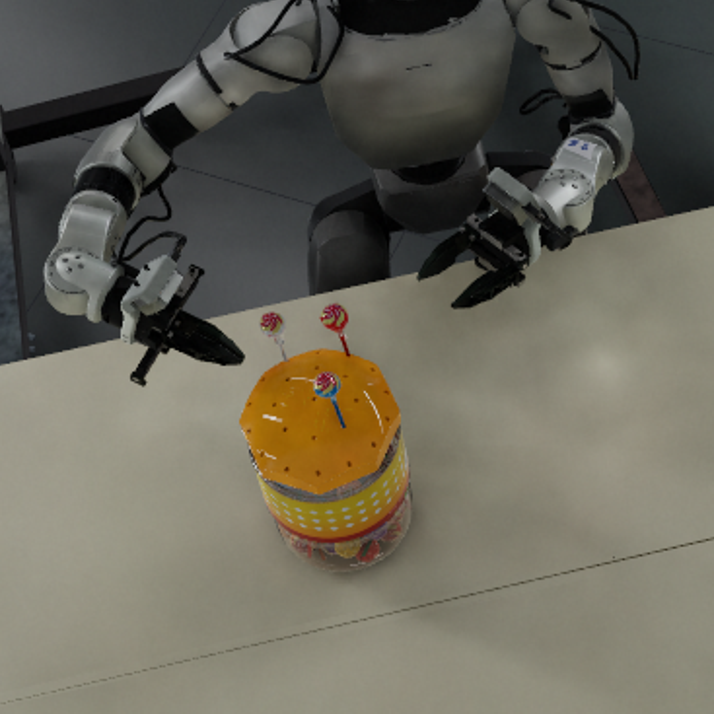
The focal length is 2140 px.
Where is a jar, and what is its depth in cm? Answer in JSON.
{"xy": [323, 532], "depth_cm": 205.9}
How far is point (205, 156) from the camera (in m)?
3.533
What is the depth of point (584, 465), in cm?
218.9
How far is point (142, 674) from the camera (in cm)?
210.0
